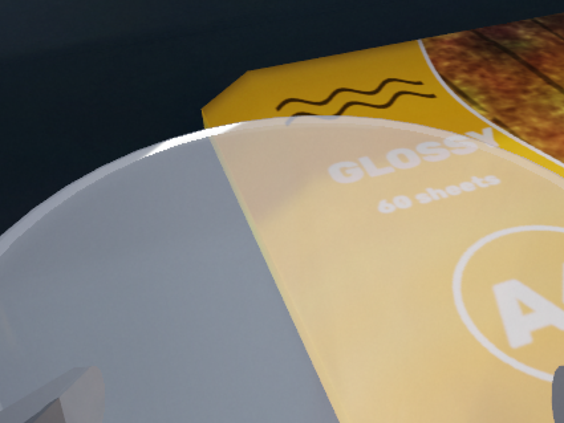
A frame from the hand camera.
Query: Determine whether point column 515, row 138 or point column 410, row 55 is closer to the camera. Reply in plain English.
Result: Looks like point column 515, row 138.
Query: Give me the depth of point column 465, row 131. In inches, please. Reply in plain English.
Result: Looks like 10.8 inches.
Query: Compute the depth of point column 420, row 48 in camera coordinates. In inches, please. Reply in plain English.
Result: Estimated at 13.2 inches.
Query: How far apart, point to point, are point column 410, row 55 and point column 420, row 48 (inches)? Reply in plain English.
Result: 0.4 inches or so.
